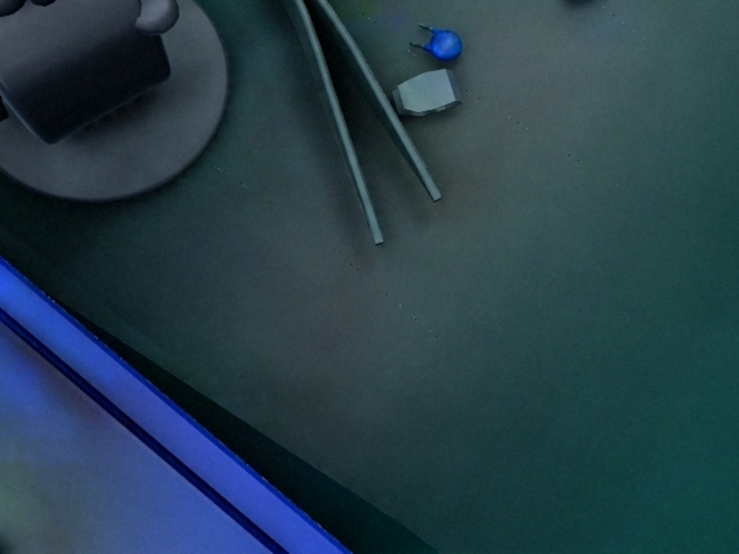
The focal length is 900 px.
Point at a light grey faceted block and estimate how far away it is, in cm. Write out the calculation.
Position in the image: (434, 95)
Edges: (395, 103), (457, 84)
Span in the image = √((457 - 395)² + (103 - 84)²) = 65 px
Real span ≈ 1.4 cm
Depth = focal length · real span / span in the image = 900 · 1.4 / 65 = 19.4 cm
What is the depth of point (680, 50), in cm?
21.1
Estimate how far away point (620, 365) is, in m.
0.190
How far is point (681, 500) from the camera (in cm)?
18.4
